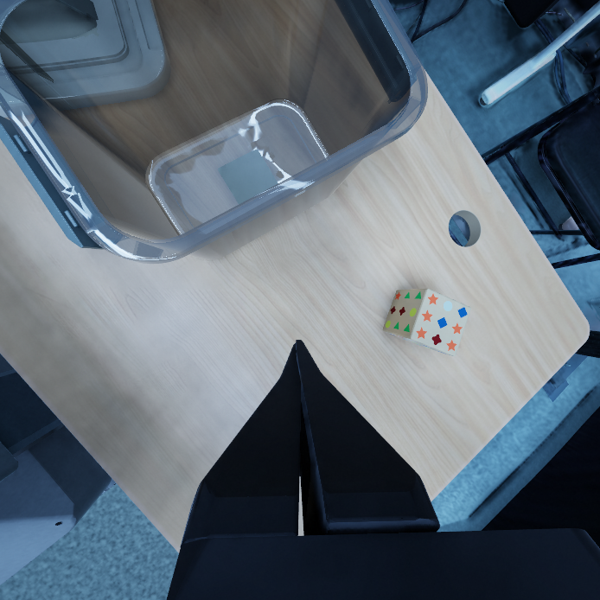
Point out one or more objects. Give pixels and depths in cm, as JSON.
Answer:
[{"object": "puzzle cube", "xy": [418, 325], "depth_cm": 22.8}, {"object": "folding chair", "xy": [588, 188], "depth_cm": 53.3}, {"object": "clear plastic storage box", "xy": [148, 103], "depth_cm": 18.2}]

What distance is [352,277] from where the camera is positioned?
27.5 centimetres

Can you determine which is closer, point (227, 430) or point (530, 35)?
point (227, 430)

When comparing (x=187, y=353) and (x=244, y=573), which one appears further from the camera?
(x=187, y=353)

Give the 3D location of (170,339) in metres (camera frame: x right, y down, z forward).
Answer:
(-0.143, 0.042, 0.244)

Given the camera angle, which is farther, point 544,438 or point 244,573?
point 544,438

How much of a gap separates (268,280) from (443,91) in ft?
4.38

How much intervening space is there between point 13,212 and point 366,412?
444mm

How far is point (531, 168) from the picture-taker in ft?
3.37

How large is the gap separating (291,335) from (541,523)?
117.8 centimetres

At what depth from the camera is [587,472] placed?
2.616 feet

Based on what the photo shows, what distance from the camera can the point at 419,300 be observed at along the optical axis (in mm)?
234

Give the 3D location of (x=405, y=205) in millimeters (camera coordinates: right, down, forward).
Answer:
(138, -126, 284)

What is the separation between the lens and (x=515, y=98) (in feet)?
3.31

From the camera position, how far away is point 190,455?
0.25m

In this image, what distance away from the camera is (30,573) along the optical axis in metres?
0.75

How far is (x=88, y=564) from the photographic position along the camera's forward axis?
0.78m

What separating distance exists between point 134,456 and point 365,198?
397 millimetres
